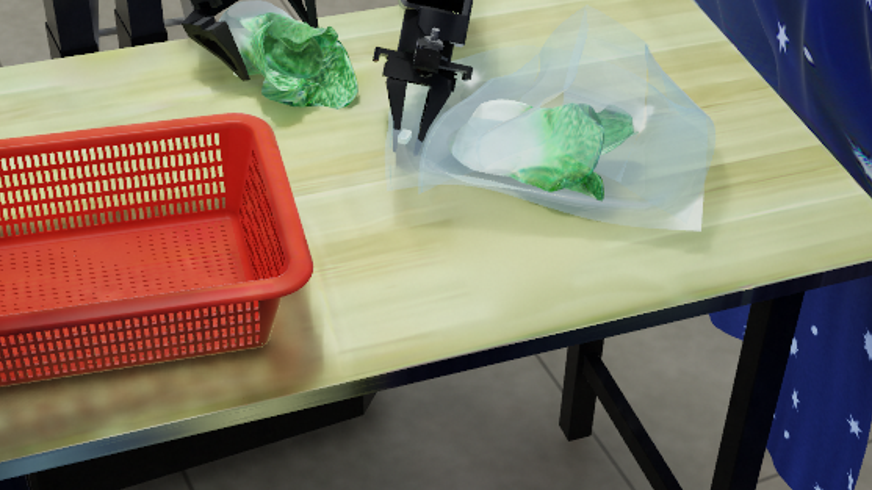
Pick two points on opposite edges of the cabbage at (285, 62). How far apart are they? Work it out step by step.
True size ≈ 9.6 cm
Endpoints: (271, 99), (302, 22)
Apparent size = √((302 − 271)² + (99 − 22)²) = 83 px
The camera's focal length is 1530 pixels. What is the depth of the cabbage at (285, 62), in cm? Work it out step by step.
Distance from the camera = focal length × true size / apparent size = 1530 × 9.6 / 83 = 177.0 cm
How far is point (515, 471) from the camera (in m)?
2.307
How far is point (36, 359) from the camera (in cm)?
136.7
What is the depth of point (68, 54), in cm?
200.6
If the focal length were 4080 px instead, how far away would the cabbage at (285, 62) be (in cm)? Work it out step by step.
Distance from the camera = focal length × true size / apparent size = 4080 × 9.6 / 83 = 471.9 cm
